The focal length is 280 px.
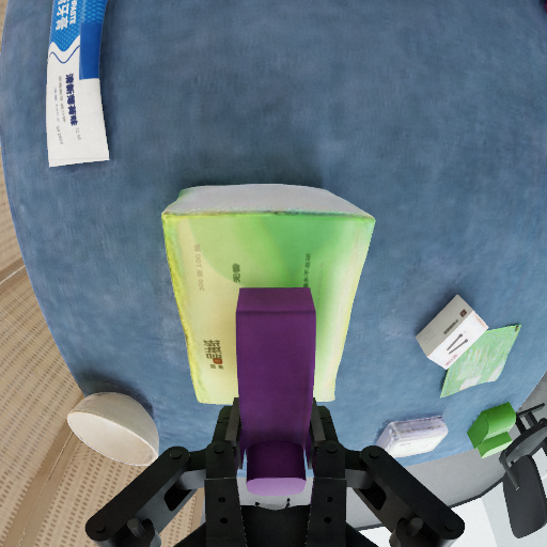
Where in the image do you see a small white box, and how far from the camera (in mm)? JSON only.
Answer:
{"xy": [466, 324], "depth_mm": 200}

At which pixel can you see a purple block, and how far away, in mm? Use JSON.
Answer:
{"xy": [291, 344], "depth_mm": 109}

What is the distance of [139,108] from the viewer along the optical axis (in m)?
0.15

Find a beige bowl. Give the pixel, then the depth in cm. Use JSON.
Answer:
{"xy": [123, 423], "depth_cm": 23.2}

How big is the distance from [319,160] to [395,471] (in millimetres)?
177

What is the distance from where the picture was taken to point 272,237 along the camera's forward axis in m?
0.12

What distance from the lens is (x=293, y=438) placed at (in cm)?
12.2

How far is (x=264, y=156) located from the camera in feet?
0.56

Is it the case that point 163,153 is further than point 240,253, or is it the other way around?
point 163,153

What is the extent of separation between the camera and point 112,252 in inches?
8.05

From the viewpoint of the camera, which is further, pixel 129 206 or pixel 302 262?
pixel 129 206

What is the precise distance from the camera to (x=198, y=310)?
5.45 inches

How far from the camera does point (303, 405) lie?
0.11m

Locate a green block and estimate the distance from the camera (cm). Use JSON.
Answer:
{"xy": [484, 437], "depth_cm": 29.8}

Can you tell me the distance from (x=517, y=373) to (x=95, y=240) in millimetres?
533

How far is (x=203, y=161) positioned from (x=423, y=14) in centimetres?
19.2

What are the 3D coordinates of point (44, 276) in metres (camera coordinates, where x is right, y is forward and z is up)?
(-0.227, 0.216, -0.003)

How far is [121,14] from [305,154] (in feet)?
0.57

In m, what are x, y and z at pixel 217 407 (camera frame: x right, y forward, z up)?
(-0.064, 0.292, -0.152)

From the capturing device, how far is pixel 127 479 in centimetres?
60.4

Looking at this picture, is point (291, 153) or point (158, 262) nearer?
point (291, 153)
